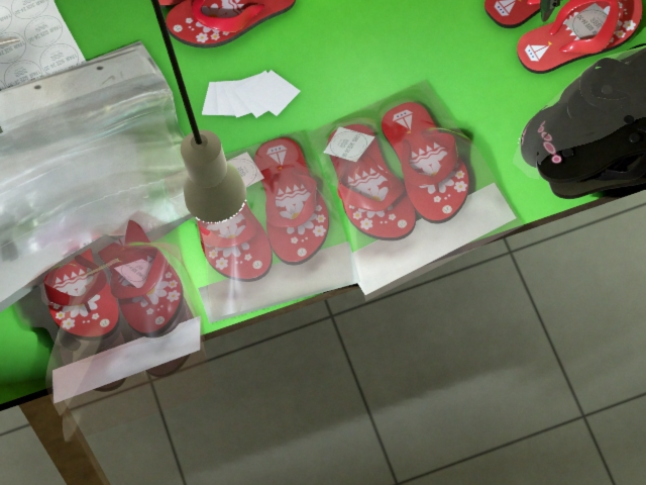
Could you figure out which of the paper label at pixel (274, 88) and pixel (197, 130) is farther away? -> The paper label at pixel (274, 88)
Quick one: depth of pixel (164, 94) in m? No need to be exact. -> 2.5 metres
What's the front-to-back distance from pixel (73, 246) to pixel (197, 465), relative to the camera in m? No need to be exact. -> 0.7 metres
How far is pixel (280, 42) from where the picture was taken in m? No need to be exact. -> 2.5 metres
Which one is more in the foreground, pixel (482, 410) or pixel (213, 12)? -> Pixel (213, 12)
